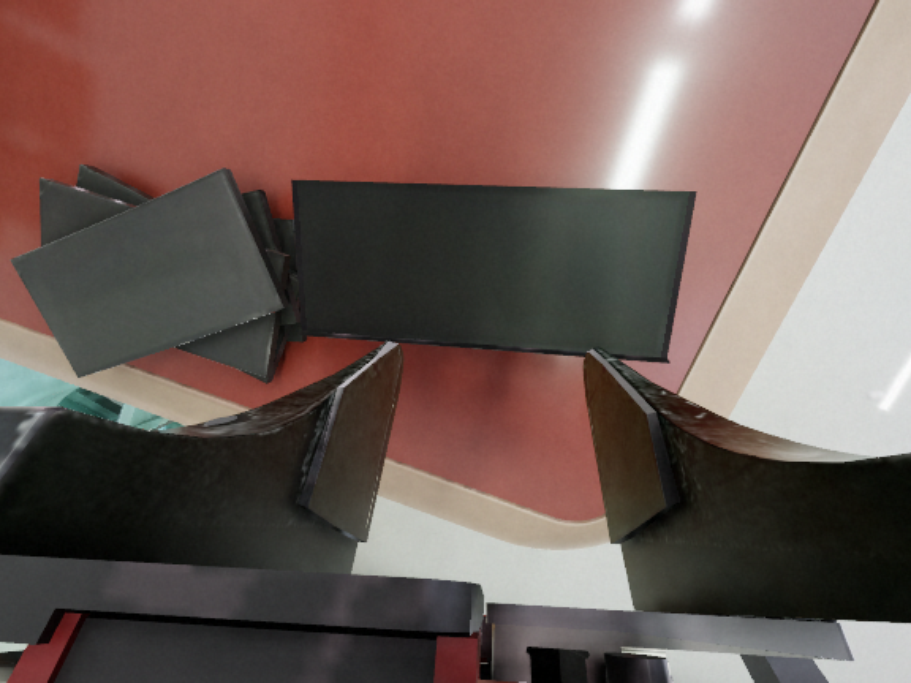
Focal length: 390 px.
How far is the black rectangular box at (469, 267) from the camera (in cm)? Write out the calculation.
True size: about 17.6 cm
Edge pixels: (297, 259), (681, 277)
Size in pixels = sqrt((681 - 297)^2 + (277 - 259)^2) = 384 px
Distance = focal length * true size / size in pixels = 390 * 17.6 / 384 = 17.9 cm
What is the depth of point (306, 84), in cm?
25.2
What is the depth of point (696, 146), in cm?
23.3
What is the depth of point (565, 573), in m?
1.245
